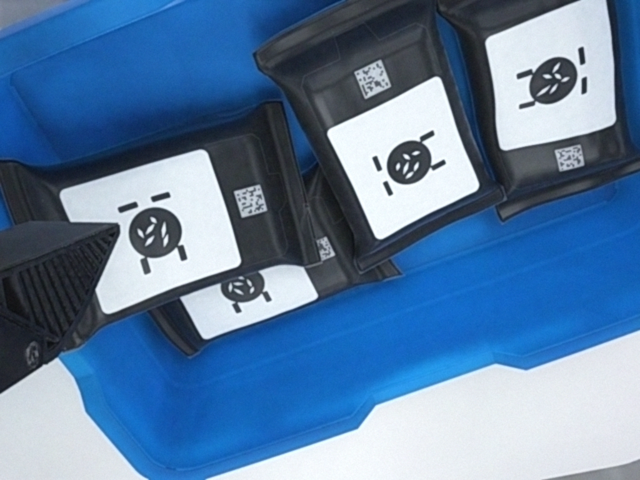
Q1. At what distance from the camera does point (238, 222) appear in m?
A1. 0.315 m.

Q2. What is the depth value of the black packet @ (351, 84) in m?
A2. 0.297 m.

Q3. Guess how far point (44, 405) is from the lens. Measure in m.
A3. 0.429 m.

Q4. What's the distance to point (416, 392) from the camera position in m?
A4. 0.467 m.

